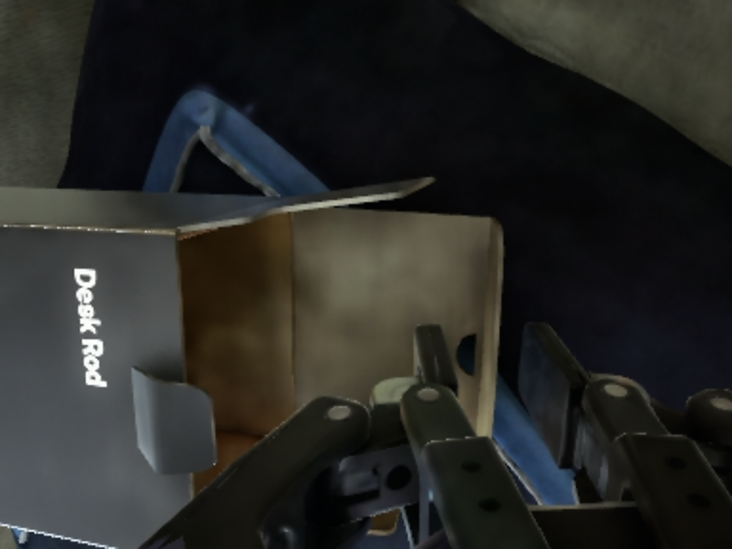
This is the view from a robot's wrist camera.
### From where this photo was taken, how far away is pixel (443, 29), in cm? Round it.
24 centimeters, roughly.

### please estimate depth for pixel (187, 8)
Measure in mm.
Close to 243 millimeters.

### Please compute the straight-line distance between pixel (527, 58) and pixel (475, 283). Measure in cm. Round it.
I'd say 11 centimeters.

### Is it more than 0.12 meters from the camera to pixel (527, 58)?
yep

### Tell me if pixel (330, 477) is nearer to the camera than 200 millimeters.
yep

